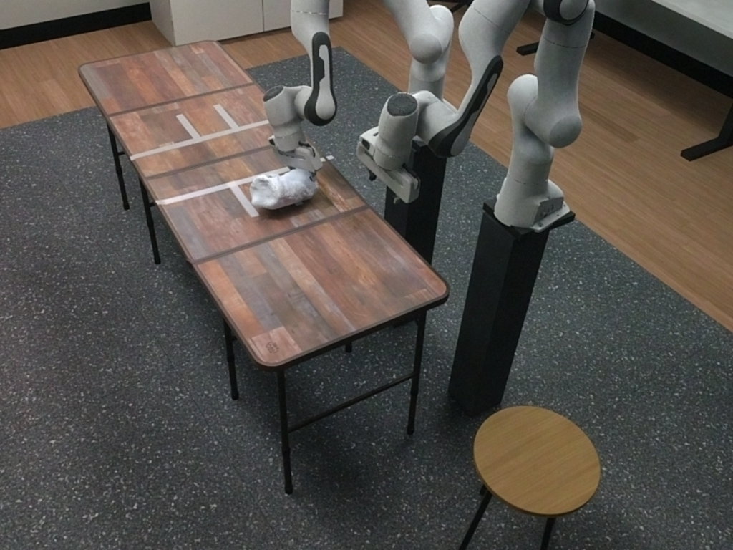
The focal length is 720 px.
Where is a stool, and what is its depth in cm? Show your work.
Pixel: (509, 445)
Opposite edges: (478, 475), (595, 492)
Apparent size = sqrt((595 - 478)^2 + (492 - 475)^2) = 118 px
Real size: about 30.3 cm
Distance = focal length * real size / apparent size = 720 * 30.3 / 118 = 184.9 cm
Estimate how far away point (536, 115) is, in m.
1.788
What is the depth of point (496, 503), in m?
2.330
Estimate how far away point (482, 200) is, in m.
3.554
